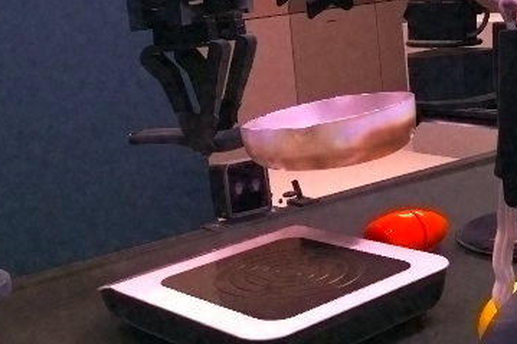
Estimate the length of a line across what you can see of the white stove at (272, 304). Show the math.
Physical span ~ 16.6 cm
Endpoints: (167, 339), (432, 253)
Span in the image = sqrt((432 - 167)**2 + (339 - 253)**2) = 279 px
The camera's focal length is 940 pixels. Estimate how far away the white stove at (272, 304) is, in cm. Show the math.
Depth = focal length * physical span / span in the image = 940 * 16.6 / 279 = 55.9 cm
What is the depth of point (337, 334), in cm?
48.8
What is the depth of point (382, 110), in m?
0.567
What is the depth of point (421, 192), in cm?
85.7
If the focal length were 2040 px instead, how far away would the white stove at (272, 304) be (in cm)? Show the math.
Depth = focal length * physical span / span in the image = 2040 * 16.6 / 279 = 121.4 cm
